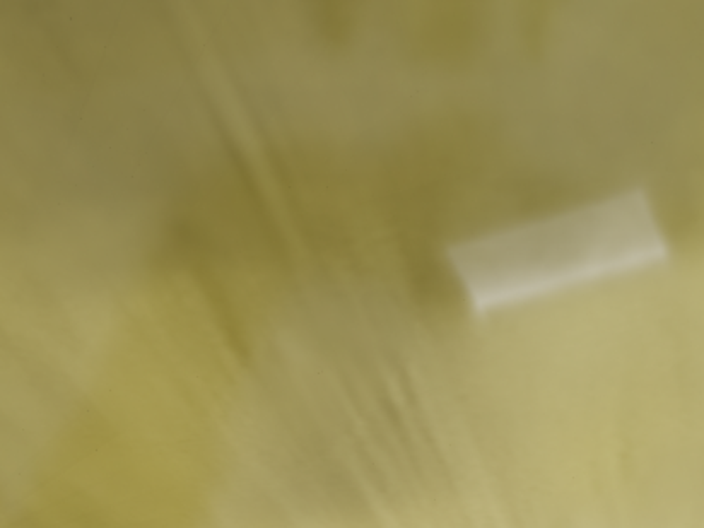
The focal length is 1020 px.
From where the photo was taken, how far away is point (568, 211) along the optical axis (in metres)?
0.14

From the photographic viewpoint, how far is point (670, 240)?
14.7 centimetres

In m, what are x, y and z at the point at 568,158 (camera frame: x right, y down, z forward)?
(0.029, -0.014, 0.138)

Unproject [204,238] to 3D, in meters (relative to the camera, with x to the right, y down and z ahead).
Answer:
(-0.022, -0.004, 0.153)

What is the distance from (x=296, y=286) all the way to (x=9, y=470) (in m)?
0.08

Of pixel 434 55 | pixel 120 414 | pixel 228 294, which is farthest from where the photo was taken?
pixel 120 414

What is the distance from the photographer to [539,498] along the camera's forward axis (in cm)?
19.7

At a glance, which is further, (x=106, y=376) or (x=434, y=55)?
(x=106, y=376)

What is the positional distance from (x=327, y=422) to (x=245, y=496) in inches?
1.19

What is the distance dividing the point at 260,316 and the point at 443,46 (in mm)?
58

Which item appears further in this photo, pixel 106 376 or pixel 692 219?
pixel 106 376

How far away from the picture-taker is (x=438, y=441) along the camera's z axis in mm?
186

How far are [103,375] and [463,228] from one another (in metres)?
0.07

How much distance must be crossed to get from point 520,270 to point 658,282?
2.1 centimetres

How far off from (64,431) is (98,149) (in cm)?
6.9

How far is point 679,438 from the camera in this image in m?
0.18

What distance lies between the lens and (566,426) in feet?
0.59

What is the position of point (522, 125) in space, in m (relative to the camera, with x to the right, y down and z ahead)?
(0.022, -0.018, 0.134)

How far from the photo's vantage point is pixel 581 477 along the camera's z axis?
0.19m

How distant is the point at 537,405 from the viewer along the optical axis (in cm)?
17.7

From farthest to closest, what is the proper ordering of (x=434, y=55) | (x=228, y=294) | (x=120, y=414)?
(x=120, y=414) > (x=228, y=294) > (x=434, y=55)

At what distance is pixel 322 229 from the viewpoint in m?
0.15

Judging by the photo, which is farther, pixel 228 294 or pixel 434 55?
pixel 228 294
